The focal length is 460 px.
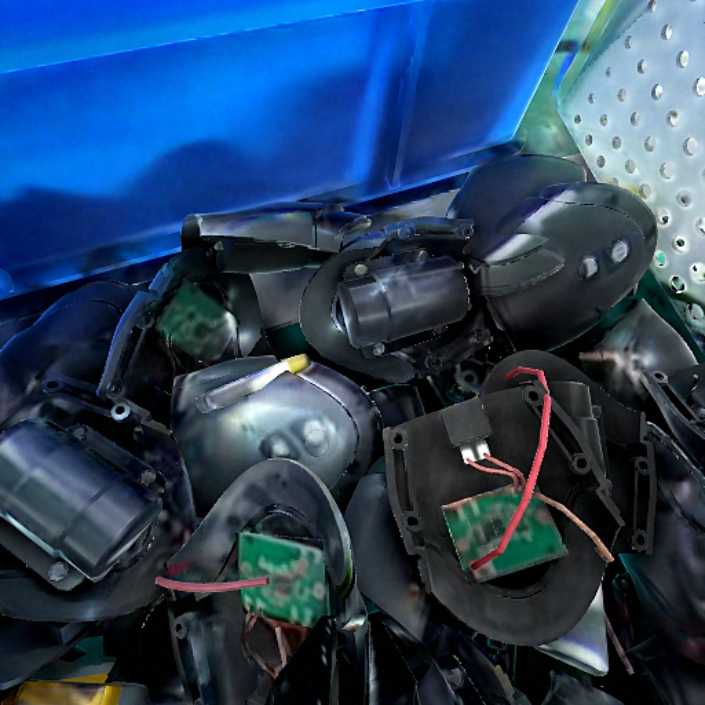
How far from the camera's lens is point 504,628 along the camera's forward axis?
4.53 inches

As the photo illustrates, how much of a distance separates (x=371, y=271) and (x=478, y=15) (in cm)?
8.4

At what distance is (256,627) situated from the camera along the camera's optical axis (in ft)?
0.370

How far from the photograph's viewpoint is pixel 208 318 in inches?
6.06

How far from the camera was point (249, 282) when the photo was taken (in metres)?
0.166

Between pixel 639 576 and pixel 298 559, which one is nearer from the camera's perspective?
pixel 298 559

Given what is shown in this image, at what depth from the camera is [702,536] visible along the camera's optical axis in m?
0.120

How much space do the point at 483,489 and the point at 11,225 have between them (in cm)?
16.6

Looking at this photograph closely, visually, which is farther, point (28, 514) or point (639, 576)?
point (639, 576)

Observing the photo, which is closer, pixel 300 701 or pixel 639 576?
pixel 300 701

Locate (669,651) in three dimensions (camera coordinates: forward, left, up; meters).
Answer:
(0.131, -0.091, -0.085)

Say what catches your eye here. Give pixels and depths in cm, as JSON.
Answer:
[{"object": "dark grey casing", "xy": [320, 234], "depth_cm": 13.4}]

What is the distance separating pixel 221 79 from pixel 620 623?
0.676 feet

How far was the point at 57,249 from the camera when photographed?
0.540 ft

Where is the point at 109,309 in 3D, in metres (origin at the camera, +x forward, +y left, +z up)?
(0.151, 0.080, 0.014)

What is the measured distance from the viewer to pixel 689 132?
156mm

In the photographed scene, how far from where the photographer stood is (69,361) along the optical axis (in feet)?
0.472

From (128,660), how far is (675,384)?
0.604 ft
